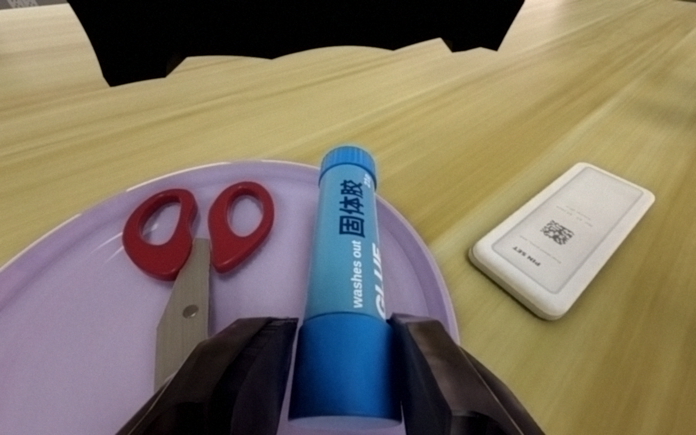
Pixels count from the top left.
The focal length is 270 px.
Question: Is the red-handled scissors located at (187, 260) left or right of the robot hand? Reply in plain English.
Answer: To reach the red-handled scissors located at (187, 260), the hand has to go left.

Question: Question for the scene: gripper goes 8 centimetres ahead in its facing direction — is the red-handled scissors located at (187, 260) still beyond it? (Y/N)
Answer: N

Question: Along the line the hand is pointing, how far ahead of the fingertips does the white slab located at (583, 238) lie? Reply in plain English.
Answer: In the pointing direction, the distance still to close between the jaws and the white slab located at (583, 238) is 0.059 metres.

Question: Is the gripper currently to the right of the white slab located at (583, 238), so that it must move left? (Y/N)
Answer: N

